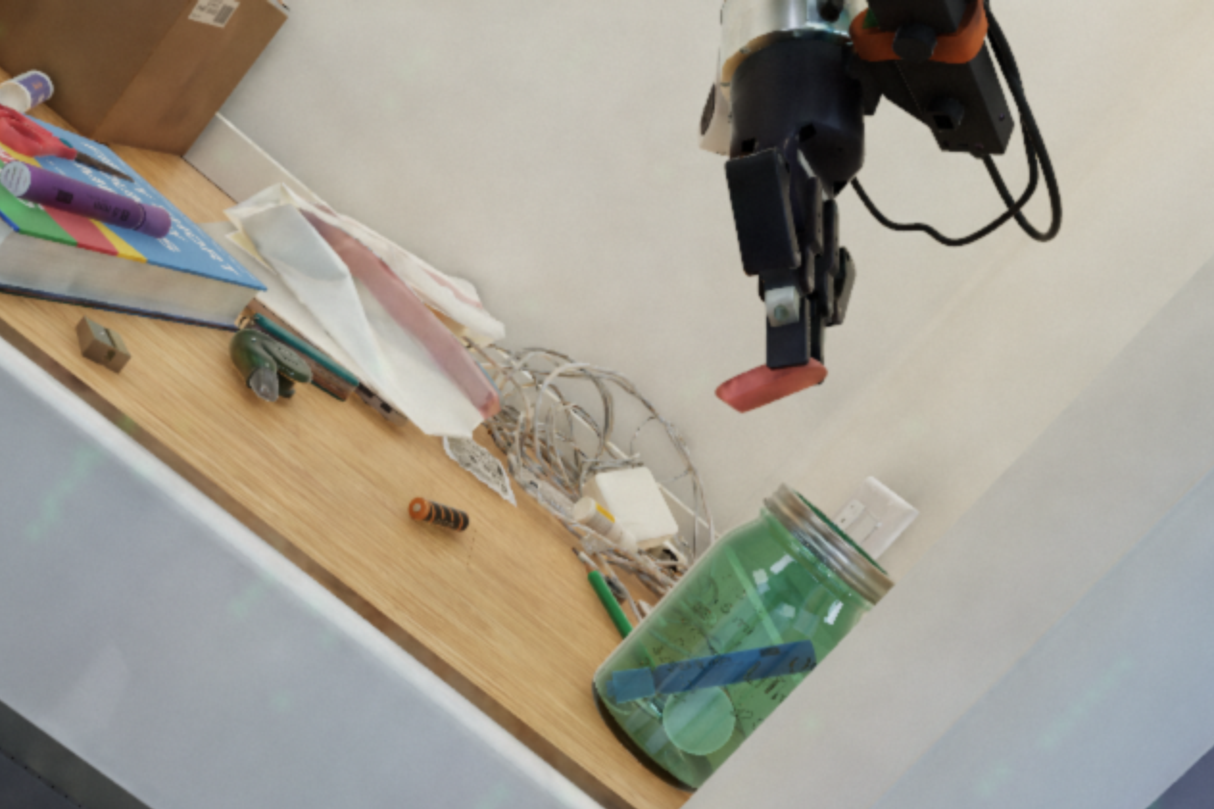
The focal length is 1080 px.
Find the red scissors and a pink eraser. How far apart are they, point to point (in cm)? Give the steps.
Red scissors: pixel (18, 137), depth ≈ 57.3 cm
Pink eraser: pixel (769, 389), depth ≈ 56.1 cm
Difference in the image plane ≈ 41.7 cm
Depth difference = 57.3 - 56.1 = 1.2 cm
Total distance = sqrt(difference in the image plane^2 + depth difference^2) = sqrt(41.7^2 + 1.2^2) = 41.7 cm
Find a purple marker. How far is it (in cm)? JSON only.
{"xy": [116, 208], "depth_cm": 57.7}
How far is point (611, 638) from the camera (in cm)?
76.5
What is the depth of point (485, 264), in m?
1.092
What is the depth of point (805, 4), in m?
0.583
